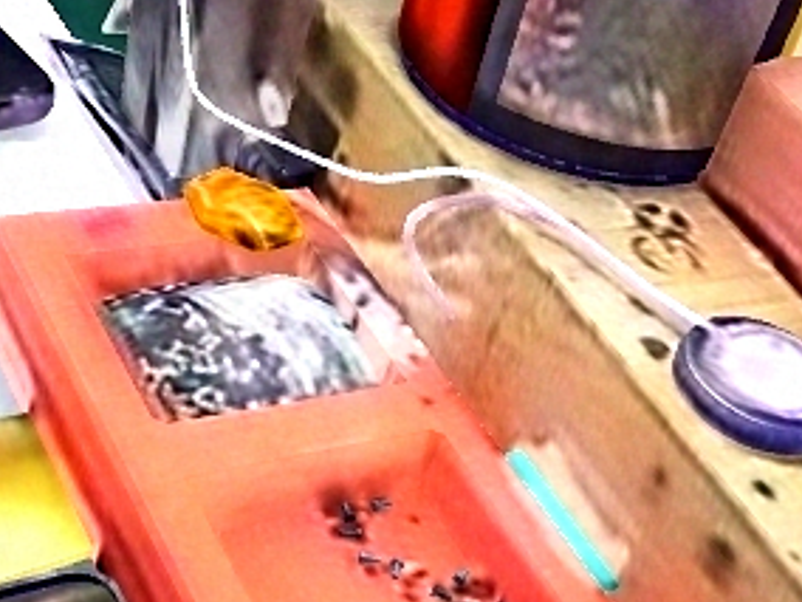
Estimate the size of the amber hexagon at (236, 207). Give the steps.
Actual span ≈ 3.2 cm
Opposite edges: (184, 187), (302, 234)
Span in the image = √((302 − 184)² + (234 − 187)²) = 127 px
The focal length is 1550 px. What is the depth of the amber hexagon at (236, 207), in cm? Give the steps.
Distance = focal length × actual span / span in the image = 1550 × 3.2 / 127 = 39.1 cm
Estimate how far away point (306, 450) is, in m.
0.329
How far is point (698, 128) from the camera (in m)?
0.360
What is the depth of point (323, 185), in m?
0.412
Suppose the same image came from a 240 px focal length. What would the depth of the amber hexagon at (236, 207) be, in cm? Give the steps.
Distance = focal length × actual span / span in the image = 240 × 3.2 / 127 = 6.0 cm
